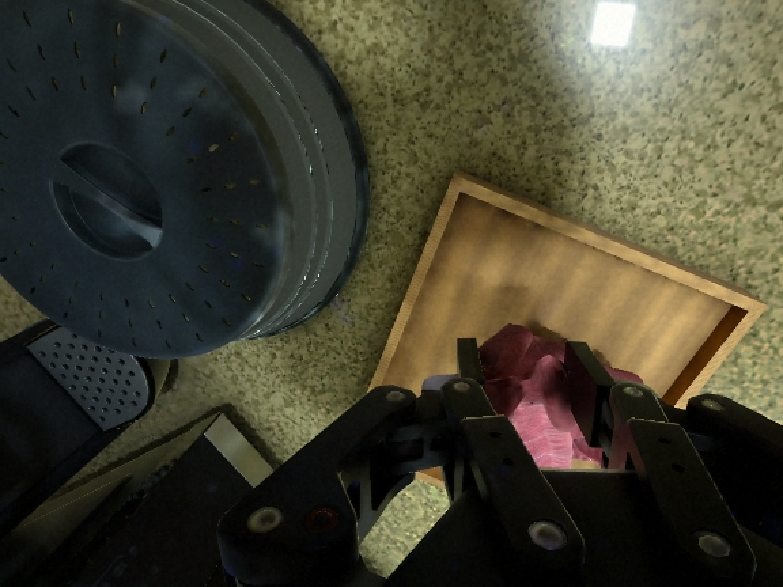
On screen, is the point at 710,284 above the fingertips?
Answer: yes
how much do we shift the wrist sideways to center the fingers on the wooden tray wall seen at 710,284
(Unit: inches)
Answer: right: 6 inches
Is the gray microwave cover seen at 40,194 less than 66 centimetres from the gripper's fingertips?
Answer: yes
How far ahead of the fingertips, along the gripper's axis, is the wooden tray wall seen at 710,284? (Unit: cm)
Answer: 12 centimetres
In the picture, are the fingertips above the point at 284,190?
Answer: no
